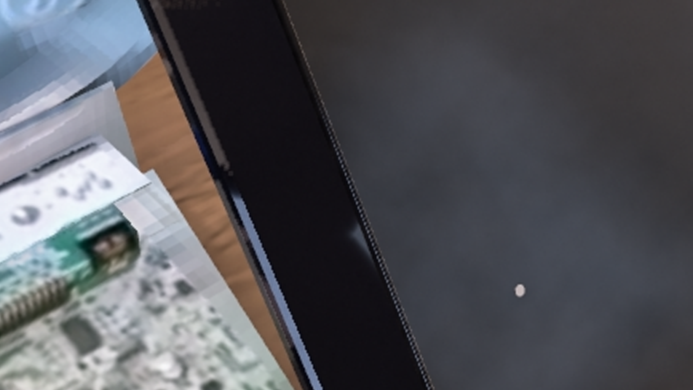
Query: how far apart the surface at (10, 29) and the surface at (692, 277)
Give it in inches. A rough figure will do.
Result: About 7 inches.
Query: Which is further off, the surface at (186, 98) or the surface at (10, 29)?
Result: The surface at (10, 29).
Query: I need the actual distance from the surface at (495, 16) to the surface at (45, 37), not the on-screen one. Give it in inches. A rough figure will do.
Result: About 6 inches.
Query: How far is the surface at (495, 16) from where the picture was taken? Give it in inches. A rough figure will do.
Result: About 7 inches.
Query: Who's closer to the camera, the surface at (45, 37) or the surface at (524, 138)?
Result: The surface at (524, 138).
Query: is the surface at (692, 277) further away than 15 inches from cam
Result: No.
Query: From the viewpoint of this shot, is the surface at (663, 235) under 20 inches away?
Result: Yes.
